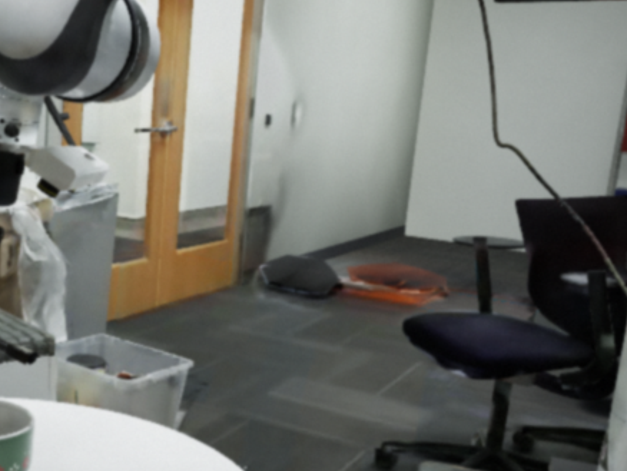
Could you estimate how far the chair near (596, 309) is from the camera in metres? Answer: 2.443 m.
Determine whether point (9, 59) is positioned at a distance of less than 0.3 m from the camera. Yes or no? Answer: No.
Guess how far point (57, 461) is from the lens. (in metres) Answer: 0.926 m.
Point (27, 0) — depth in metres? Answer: 0.596 m.
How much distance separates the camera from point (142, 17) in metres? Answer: 0.708 m.
